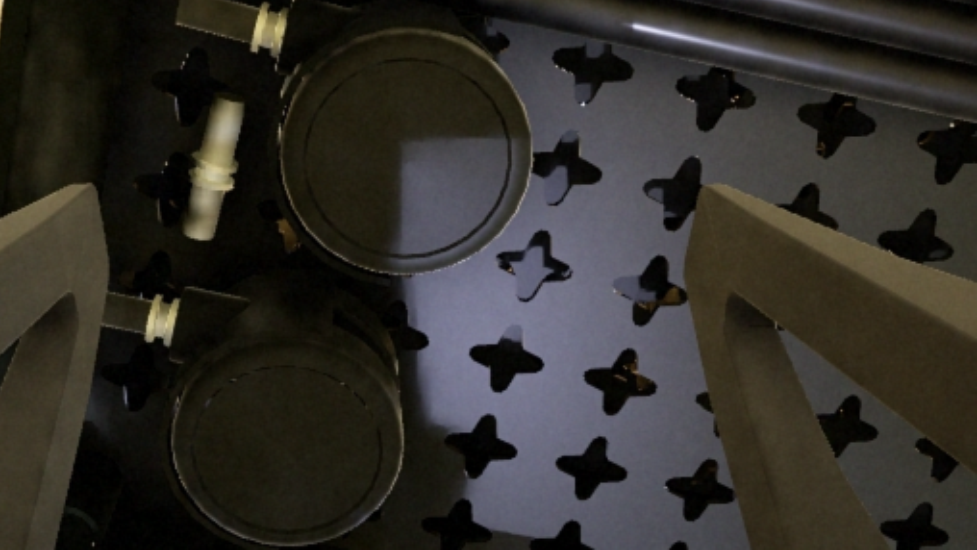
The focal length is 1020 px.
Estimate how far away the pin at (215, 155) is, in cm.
20.3
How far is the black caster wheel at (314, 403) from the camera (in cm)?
19.2
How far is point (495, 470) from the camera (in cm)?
22.9
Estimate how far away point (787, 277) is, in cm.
10.2
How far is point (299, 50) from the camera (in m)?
0.18
